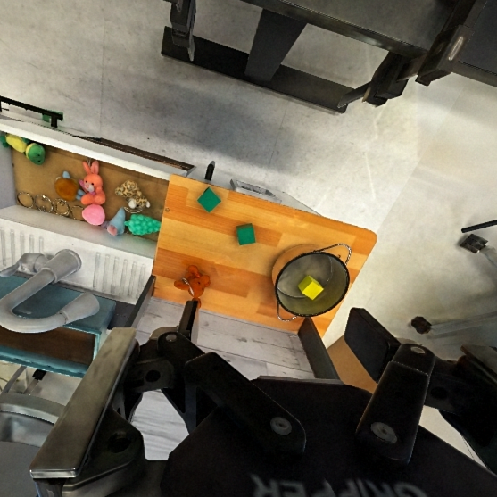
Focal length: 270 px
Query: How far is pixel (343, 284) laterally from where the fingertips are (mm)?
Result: Should be 188 mm to the right.
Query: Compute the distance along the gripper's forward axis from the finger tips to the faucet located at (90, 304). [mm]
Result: Estimated 207 mm.
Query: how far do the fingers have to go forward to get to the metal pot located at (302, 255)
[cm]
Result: Still 29.0 cm.
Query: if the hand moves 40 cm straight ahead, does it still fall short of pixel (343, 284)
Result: nope
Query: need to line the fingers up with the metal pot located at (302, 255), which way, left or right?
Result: Easy: right.
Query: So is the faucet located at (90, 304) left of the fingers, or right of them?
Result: Confirmed: left.
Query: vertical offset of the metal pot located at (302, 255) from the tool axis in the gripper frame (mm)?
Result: You'd move 48 mm down.
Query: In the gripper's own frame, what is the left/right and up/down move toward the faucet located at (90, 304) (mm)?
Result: Move 228 mm to the left and 106 mm down.
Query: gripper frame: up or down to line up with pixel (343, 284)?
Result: In gripper coordinates, the vertical direction toward pixel (343, 284) is down.
